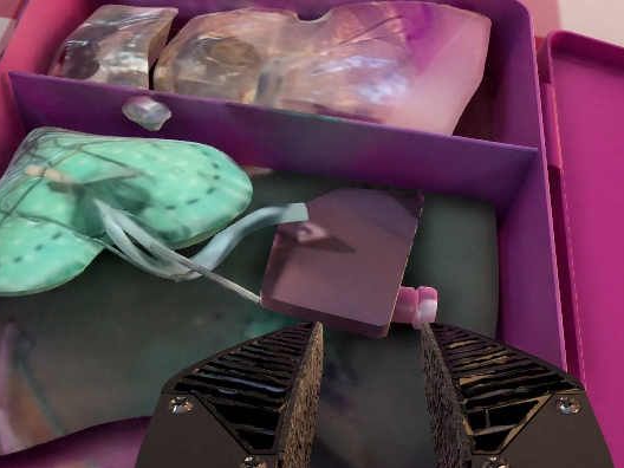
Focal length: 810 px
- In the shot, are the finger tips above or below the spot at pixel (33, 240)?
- Below
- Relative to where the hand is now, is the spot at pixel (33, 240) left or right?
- Left
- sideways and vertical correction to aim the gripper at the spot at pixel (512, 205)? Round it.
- Right: 0.05m; up: 0.01m
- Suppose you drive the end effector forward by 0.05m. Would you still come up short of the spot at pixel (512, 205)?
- Yep
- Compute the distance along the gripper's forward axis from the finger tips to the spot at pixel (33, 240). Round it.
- 0.01m
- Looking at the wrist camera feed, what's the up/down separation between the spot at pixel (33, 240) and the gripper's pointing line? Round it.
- Up: 0.02m
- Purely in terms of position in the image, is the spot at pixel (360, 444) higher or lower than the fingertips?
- Lower
